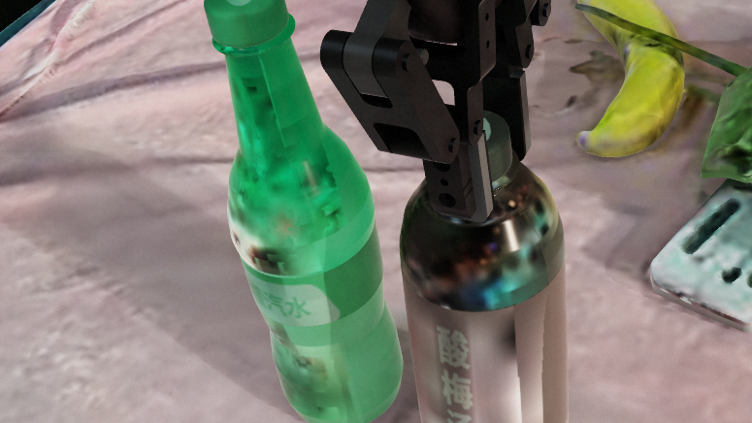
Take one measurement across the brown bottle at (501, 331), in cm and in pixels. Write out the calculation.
Physical size ≈ 6.3 cm
Edges: (409, 341), (567, 325)
Size in the image = √((567 - 409)² + (341 - 325)²) = 159 px
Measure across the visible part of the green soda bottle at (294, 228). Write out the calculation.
Physical size ≈ 6.1 cm
Edges: (236, 248), (374, 202)
Size in the image = √((374 - 236)² + (248 - 202)²) = 145 px
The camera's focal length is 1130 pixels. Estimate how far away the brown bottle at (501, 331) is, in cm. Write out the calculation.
Depth = focal length · physical size / size in the image = 1130 · 6.3 / 159 = 44.8 cm
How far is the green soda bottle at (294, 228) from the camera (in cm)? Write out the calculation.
Depth = focal length · physical size / size in the image = 1130 · 6.1 / 145 = 47.5 cm
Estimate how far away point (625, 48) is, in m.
0.71
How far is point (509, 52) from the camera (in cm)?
39.3
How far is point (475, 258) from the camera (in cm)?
40.4
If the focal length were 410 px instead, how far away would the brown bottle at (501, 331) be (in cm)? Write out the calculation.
Depth = focal length · physical size / size in the image = 410 · 6.3 / 159 = 16.2 cm
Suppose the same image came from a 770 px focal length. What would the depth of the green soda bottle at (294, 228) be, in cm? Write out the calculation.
Depth = focal length · physical size / size in the image = 770 · 6.1 / 145 = 32.4 cm
